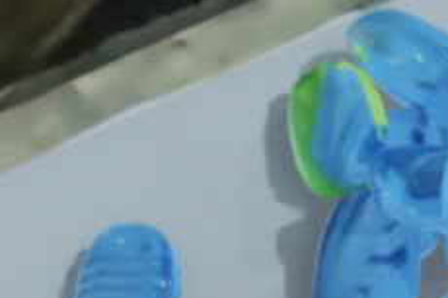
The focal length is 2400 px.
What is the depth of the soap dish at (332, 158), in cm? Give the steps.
Physical span ≈ 5.9 cm
Opposite edges: (290, 140), (385, 113)
Apparent span = √((385 − 290)² + (140 − 113)²) = 99 px
Distance = focal length × physical span / apparent span = 2400 × 5.9 / 99 = 143.0 cm
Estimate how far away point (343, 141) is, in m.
1.391
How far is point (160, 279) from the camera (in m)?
1.326
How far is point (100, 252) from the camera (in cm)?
133.9
